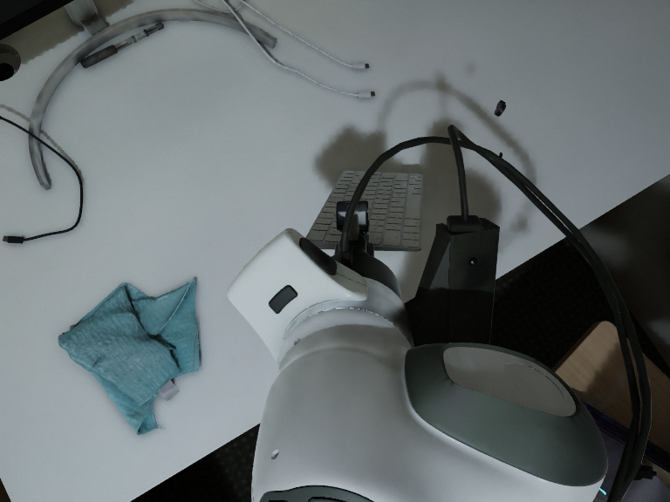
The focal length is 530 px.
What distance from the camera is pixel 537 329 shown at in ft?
5.756

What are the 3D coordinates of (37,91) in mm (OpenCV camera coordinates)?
(-445, -239, 791)

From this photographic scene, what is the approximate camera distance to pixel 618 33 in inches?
36.77

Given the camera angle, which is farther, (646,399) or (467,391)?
(646,399)

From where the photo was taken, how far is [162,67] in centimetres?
82.3

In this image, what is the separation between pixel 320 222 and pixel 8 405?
484mm

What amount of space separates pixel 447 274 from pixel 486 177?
53.0cm

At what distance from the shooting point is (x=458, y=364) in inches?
10.66

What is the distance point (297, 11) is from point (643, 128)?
612mm

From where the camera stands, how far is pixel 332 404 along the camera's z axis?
243mm

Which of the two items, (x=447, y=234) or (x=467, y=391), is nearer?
(x=467, y=391)

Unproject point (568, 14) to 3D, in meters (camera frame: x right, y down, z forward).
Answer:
(0.411, -0.417, 0.932)

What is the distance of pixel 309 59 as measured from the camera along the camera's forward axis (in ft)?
2.802

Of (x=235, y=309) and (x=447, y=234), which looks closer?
(x=447, y=234)

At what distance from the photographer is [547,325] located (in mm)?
1761

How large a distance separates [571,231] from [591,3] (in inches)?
28.71

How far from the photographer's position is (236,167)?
0.797 m

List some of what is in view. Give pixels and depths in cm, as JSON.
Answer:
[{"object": "black charging cable", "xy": [19, 239], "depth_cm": 73.0}, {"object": "teal towel", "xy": [125, 350], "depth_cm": 68.1}, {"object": "white cable", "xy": [363, 94], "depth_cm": 83.9}]
